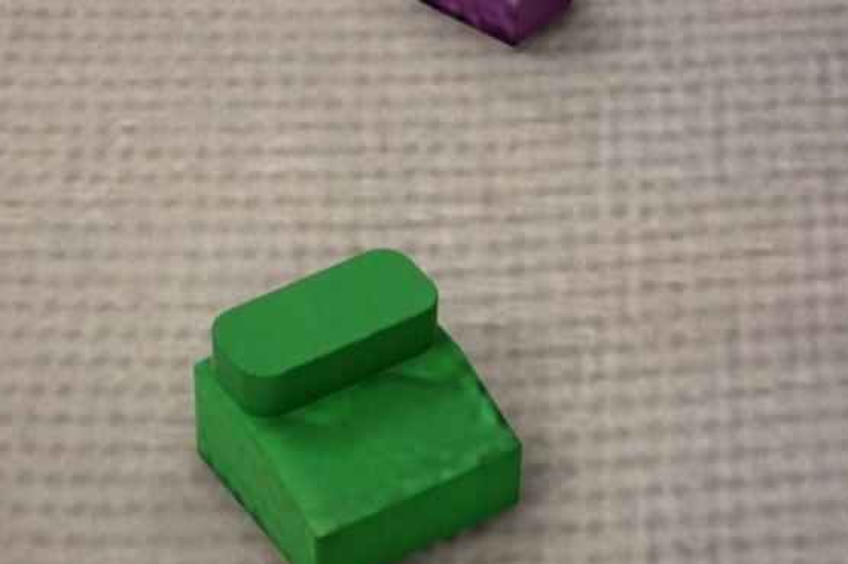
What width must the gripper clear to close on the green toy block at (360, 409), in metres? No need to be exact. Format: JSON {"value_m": 0.07}
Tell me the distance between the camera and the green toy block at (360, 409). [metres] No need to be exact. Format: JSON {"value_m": 0.84}
